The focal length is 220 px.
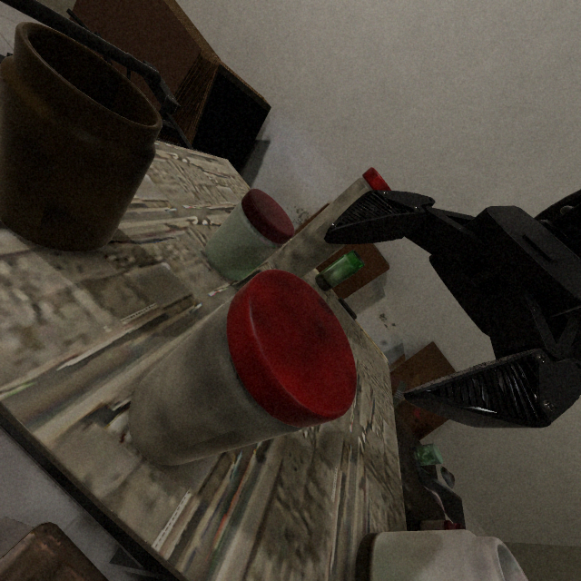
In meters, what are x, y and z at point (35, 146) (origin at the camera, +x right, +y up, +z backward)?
(-0.171, 0.096, -0.148)

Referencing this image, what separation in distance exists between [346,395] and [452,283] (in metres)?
0.129

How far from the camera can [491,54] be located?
1.170 meters

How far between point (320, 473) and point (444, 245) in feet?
1.023

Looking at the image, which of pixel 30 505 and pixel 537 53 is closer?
pixel 30 505

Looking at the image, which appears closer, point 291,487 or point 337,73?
point 291,487

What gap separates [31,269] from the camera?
190 mm

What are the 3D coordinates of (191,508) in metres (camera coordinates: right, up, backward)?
(-0.082, -0.179, -0.181)

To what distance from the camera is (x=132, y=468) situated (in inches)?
6.65

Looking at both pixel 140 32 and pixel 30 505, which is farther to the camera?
pixel 140 32

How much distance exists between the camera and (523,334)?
12.7 centimetres

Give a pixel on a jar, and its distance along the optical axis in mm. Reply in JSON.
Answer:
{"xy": [211, 393], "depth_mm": 116}

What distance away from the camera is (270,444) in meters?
0.262

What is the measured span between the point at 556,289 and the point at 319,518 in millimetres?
319

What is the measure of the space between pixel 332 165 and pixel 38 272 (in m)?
1.787

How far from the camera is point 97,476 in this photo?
0.508 ft

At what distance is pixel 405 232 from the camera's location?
0.172 m

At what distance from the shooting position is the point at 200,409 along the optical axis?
0.402ft
